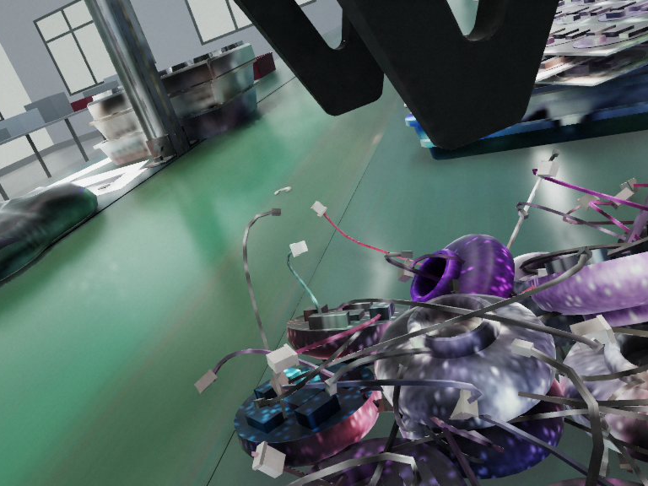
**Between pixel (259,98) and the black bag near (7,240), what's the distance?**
0.665 m

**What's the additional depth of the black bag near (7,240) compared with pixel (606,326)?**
0.321 m

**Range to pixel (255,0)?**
0.115 m

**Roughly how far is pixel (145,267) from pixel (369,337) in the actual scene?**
0.224 m

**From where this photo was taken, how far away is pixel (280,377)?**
0.148 m

